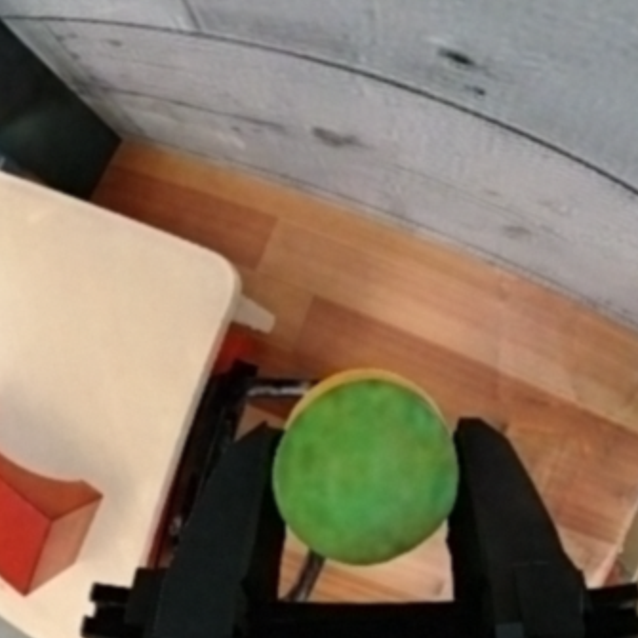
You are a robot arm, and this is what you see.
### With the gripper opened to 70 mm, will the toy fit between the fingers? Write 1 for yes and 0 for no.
1

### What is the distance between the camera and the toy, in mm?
approx. 77 mm

